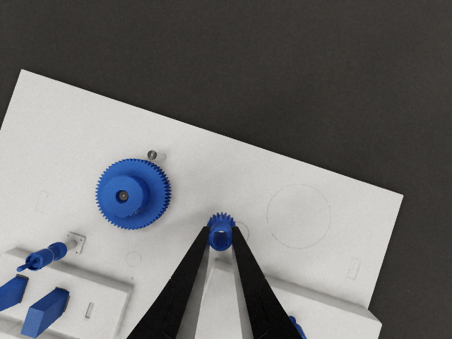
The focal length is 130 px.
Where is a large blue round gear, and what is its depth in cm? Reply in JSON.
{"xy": [121, 212], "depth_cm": 10.5}
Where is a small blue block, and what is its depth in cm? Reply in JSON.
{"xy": [13, 292], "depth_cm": 10.9}
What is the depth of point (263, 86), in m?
0.134
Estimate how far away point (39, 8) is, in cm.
13.3
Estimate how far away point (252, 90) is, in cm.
13.4
